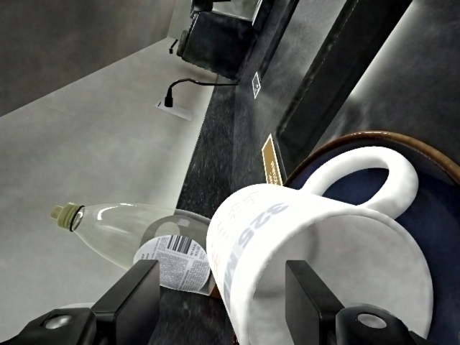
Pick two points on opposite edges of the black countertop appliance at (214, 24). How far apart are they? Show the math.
Actual span ~ 28.4 cm
Edges: (189, 14), (256, 41)
Span in pixels = sqrt((256 - 189)**2 + (41 - 14)**2) = 72 px
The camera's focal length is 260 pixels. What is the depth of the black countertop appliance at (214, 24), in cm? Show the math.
Distance from the camera = focal length * actual span / span in pixels = 260 * 28.4 / 72 = 102.6 cm
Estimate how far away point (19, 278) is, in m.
0.294
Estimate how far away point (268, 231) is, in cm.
10.0
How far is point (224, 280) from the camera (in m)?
0.117
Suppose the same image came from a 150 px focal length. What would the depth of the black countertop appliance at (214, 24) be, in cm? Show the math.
Distance from the camera = focal length * actual span / span in pixels = 150 * 28.4 / 72 = 59.2 cm
